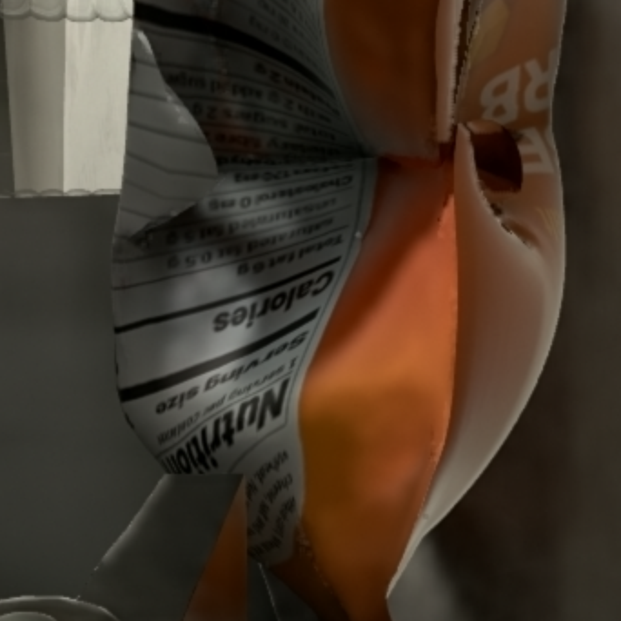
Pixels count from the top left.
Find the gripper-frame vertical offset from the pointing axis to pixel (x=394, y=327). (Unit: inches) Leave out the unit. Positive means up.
0.8
